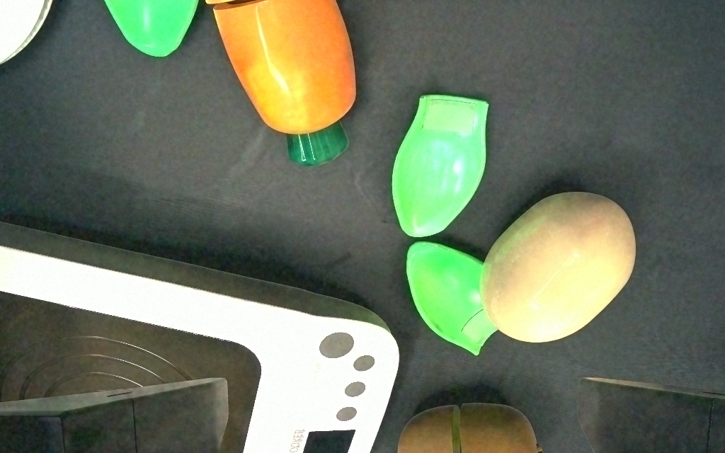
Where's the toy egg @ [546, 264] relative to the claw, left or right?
Confirmed: right.
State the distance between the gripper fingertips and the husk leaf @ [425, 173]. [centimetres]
That's about 10.3 cm.
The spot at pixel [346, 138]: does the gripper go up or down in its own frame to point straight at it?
It's up.
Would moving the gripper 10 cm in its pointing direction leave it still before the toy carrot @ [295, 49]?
No
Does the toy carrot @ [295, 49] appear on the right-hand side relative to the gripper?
No
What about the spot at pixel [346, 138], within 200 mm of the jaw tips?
Yes
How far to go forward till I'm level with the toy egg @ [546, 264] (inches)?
Approximately 2.5 in.
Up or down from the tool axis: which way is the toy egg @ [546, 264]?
It's up.
